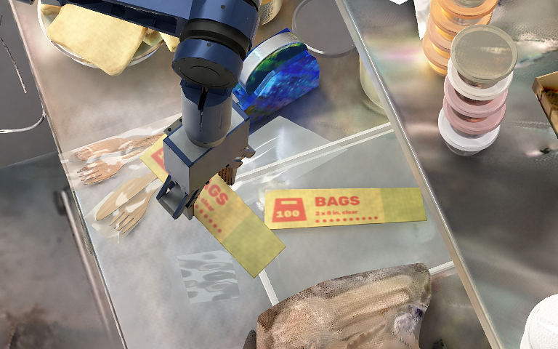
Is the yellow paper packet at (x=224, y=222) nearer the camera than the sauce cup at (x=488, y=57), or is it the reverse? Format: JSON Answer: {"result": "sauce cup"}
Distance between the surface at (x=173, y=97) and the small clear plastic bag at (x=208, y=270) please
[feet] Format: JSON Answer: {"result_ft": 0.8}
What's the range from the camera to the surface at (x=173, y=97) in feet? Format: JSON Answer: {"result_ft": 6.0}
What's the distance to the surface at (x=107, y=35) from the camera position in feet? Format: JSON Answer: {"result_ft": 5.8}
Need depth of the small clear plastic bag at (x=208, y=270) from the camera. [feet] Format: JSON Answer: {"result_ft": 5.6}
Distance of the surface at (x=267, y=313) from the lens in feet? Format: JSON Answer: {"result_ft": 5.5}
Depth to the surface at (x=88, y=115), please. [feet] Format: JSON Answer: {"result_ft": 5.9}
